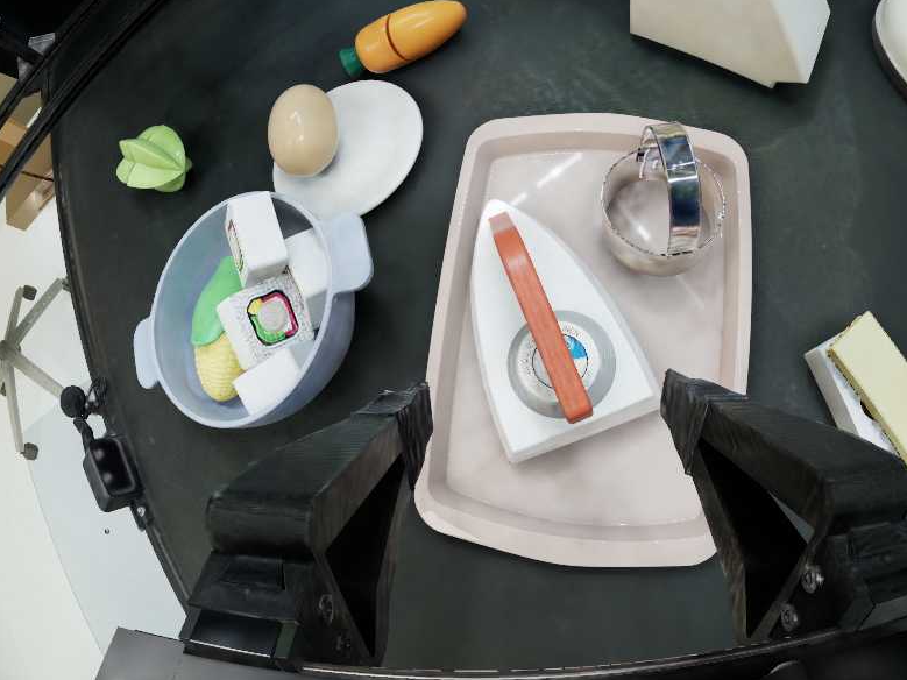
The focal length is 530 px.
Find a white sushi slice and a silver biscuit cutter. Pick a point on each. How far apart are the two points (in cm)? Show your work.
White sushi slice: at (256, 243), depth: about 22.1 cm
Silver biscuit cutter: at (688, 188), depth: about 18.3 cm
Gap across the image: about 18.5 cm
Depth gap = 22.1 - 18.3 = 3.8 cm
Straight-line distance = sqrt(gap across the image^2 + depth gap^2) = sqrt(18.5^2 + 3.8^2) = 18.9 cm
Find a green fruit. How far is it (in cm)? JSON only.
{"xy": [157, 143], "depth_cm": 28.8}
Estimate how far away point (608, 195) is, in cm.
24.7
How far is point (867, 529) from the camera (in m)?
0.070
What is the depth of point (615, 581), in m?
0.238
